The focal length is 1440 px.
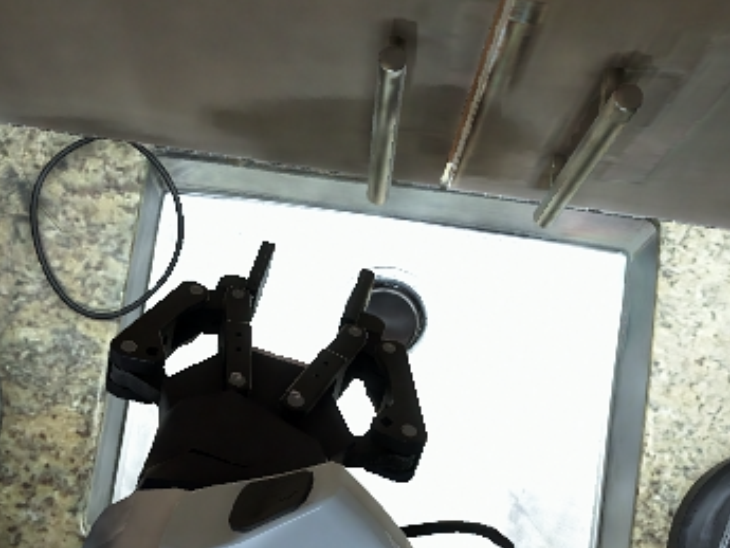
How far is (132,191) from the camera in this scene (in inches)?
55.92

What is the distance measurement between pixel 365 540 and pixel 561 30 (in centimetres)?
22.6

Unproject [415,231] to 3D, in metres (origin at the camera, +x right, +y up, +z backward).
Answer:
(0.056, 0.046, -1.577)

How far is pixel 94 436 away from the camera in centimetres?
137.0

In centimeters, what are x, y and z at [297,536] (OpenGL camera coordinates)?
(-2.2, -8.7, -47.6)

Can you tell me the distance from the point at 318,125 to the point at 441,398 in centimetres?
83.4

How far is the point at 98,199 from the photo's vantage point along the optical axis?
1.417m

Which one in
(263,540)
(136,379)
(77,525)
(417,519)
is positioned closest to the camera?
(263,540)

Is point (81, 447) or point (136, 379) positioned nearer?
point (136, 379)

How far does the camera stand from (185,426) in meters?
0.551

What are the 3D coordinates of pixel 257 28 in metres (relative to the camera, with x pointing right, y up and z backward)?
(-0.047, 0.107, -0.624)

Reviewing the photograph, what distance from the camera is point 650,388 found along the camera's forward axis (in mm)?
1400

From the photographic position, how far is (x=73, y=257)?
4.608ft

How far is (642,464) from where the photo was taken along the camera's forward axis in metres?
1.385

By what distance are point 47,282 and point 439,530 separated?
898 mm

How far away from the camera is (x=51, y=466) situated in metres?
1.362

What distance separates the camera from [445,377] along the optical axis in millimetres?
1552

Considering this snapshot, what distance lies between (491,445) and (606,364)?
15.2cm

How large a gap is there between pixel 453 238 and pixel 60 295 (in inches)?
17.30

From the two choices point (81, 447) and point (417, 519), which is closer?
point (81, 447)

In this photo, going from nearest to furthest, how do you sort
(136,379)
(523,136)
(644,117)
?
(136,379)
(644,117)
(523,136)

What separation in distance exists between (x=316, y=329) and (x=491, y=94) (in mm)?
913

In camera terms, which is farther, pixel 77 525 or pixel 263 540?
pixel 77 525
